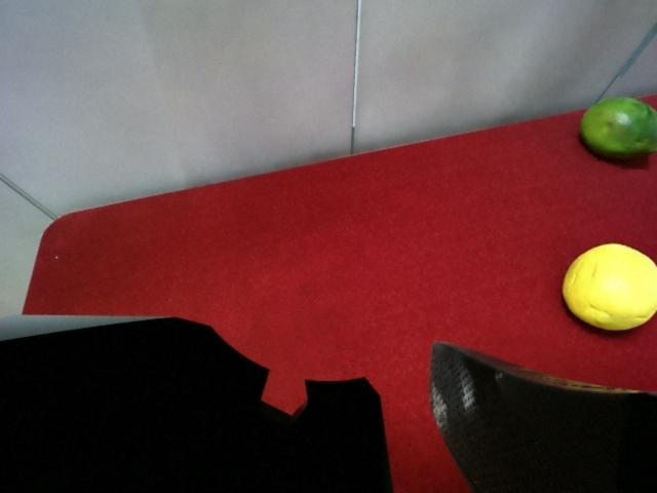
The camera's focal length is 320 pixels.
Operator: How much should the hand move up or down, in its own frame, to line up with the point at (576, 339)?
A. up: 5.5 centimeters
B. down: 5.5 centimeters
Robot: B
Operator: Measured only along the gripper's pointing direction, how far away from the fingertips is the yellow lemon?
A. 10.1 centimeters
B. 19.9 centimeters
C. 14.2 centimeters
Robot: C
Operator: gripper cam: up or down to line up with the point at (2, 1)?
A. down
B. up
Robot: B
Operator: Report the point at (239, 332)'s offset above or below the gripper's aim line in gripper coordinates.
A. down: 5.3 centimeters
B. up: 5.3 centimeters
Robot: A
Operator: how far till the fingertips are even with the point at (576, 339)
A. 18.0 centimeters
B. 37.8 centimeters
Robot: A
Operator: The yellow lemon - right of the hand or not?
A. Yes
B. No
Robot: A
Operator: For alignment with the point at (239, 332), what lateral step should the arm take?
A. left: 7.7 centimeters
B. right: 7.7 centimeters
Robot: A
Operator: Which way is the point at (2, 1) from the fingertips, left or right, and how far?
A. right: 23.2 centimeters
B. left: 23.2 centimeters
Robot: B
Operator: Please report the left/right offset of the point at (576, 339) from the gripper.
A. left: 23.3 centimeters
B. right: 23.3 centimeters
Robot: B
